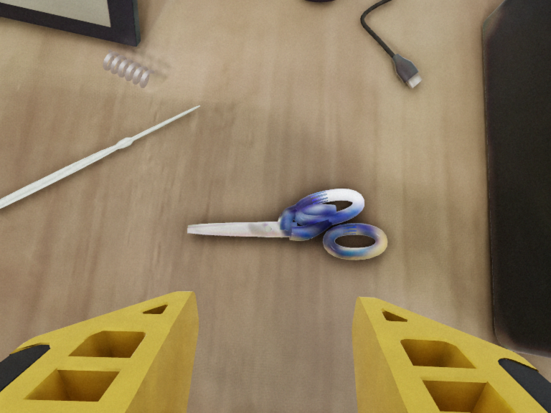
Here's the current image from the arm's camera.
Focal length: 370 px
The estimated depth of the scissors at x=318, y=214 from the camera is 24.9 cm.
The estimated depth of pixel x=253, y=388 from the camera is 22.5 cm.
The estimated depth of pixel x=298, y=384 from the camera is 22.9 cm.
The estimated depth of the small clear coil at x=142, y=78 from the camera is 25.0 cm.
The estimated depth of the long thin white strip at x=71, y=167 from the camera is 24.0 cm.
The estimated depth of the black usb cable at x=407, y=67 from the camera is 28.5 cm.
